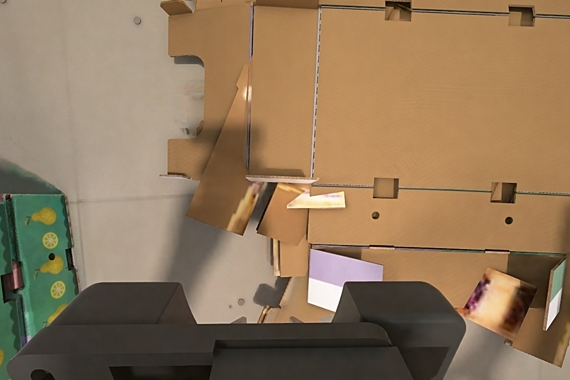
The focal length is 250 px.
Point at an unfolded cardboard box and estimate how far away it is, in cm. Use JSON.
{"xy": [507, 116], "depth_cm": 35.6}
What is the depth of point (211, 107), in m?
0.363
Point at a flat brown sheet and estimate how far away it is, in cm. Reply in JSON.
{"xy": [495, 309], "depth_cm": 36.0}
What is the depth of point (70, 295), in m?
0.415
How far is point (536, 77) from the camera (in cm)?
35.2
